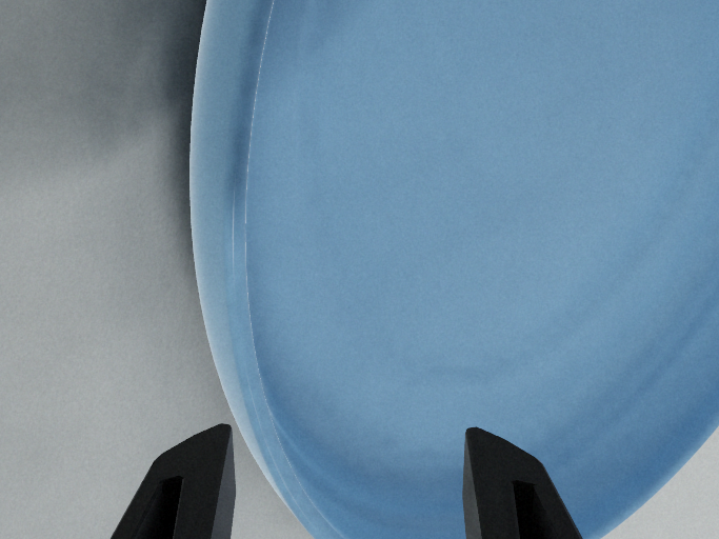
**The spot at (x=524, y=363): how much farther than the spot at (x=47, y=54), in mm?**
about 98mm

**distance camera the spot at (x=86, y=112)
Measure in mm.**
about 160mm

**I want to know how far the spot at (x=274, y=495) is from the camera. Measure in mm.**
about 217mm

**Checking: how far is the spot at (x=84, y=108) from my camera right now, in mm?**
about 159mm

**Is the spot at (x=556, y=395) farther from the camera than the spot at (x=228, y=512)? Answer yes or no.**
yes

